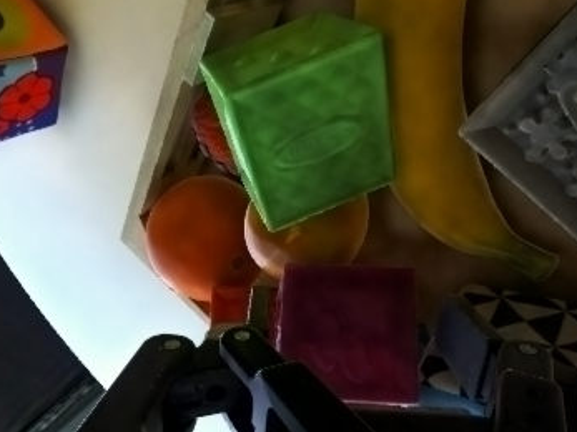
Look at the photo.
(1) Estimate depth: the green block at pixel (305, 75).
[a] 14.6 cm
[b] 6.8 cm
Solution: a
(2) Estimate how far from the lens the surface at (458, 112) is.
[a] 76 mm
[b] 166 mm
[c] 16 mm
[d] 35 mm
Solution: b
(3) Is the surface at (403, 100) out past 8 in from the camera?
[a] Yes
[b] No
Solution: b
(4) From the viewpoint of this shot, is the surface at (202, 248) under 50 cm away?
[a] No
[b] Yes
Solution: b
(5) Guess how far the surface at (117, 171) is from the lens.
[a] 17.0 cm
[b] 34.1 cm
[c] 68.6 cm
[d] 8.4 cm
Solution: b
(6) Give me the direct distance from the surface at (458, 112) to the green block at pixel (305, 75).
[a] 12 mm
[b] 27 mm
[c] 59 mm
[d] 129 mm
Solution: c
